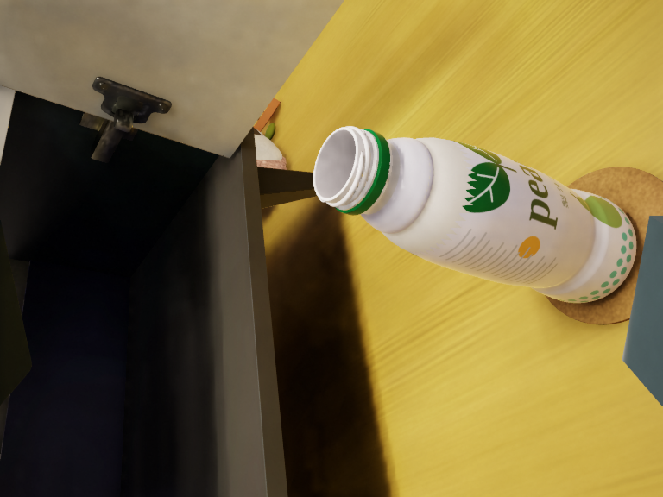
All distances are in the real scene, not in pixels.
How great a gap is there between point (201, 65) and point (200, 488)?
1.103ft

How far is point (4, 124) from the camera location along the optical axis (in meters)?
0.443

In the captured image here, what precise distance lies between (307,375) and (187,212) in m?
0.215

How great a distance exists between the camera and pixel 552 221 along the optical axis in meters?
0.305

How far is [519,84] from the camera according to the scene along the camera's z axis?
46.3 cm

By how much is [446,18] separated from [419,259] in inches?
9.02

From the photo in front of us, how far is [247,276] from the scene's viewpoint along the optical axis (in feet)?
1.589

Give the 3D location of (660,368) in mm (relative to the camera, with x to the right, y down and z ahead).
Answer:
(38, 14, 69)

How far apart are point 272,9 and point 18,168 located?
0.307 meters

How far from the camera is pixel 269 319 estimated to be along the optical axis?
468 mm

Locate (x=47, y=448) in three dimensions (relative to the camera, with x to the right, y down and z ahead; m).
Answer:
(-0.290, 0.205, 0.609)

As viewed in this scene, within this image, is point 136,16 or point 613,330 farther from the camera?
point 136,16

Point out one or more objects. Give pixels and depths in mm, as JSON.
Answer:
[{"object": "white drink bottle", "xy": [430, 198], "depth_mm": 273}]

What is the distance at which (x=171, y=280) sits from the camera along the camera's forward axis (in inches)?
24.95

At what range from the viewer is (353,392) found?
1.817 ft

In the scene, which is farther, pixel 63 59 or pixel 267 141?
pixel 267 141

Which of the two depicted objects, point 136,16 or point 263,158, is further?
point 263,158

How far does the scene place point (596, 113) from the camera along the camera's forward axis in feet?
1.314
